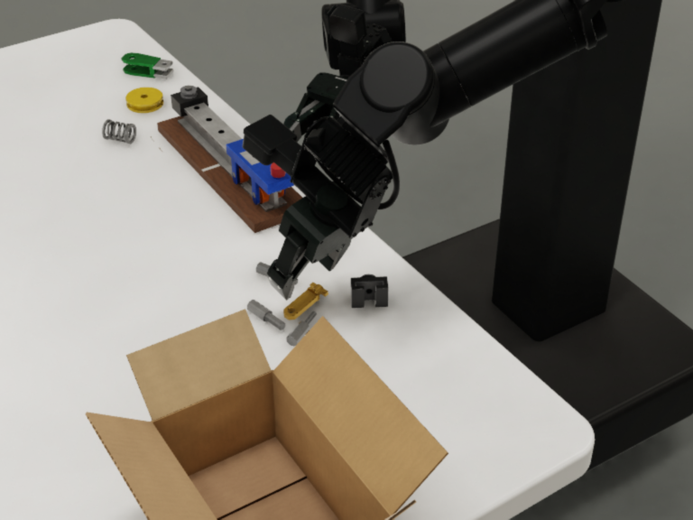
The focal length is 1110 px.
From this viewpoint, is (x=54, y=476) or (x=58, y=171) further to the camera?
(x=58, y=171)

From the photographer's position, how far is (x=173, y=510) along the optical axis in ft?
3.090

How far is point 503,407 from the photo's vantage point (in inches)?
47.66

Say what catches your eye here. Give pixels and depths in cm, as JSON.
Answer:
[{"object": "stop", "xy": [365, 287], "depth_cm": 133.8}, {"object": "golden bar", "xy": [300, 303], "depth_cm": 133.1}, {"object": "green bracket", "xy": [142, 63], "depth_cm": 176.7}, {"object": "cardboard box", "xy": [307, 412], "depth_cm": 106.6}, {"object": "sheave", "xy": [140, 100], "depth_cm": 169.6}]

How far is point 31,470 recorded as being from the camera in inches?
45.11

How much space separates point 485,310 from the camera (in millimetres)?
2162

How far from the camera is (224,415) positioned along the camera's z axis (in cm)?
110.9

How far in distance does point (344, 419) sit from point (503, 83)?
1.230ft

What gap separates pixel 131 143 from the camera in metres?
1.625

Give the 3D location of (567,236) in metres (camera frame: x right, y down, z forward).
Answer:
(0.390, -0.041, 1.953)

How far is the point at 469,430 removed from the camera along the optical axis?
1.185 metres

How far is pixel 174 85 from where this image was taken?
1762 mm

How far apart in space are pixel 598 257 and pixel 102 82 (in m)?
0.935

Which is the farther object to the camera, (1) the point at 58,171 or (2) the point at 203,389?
(1) the point at 58,171

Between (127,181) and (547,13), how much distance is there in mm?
693

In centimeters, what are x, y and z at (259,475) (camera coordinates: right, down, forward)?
(-8.8, 21.8, 112.9)

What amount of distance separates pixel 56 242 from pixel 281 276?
361 millimetres

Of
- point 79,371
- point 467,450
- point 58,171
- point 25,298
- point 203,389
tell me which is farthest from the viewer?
point 58,171
